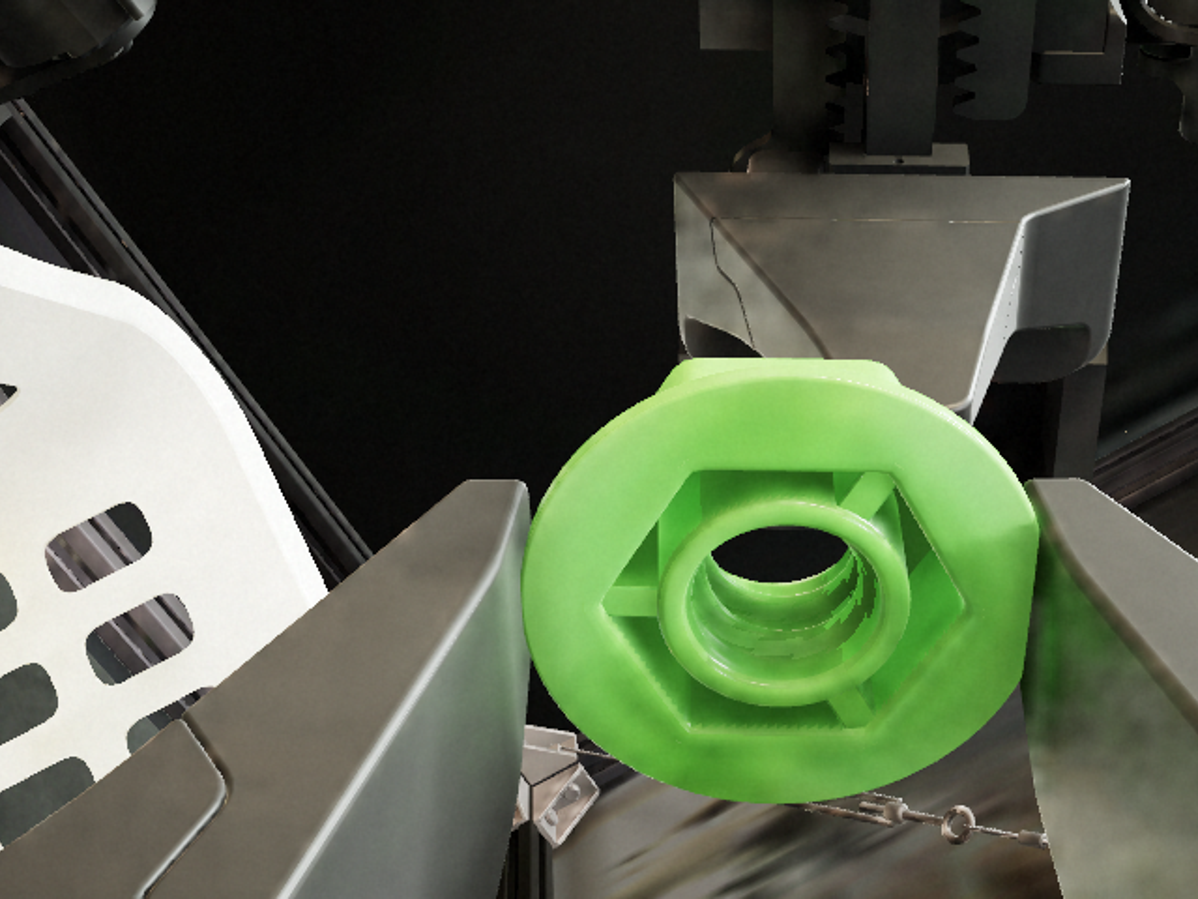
Looking at the green nut at (747, 712), how wide is it?
=> 1.3 inches wide.
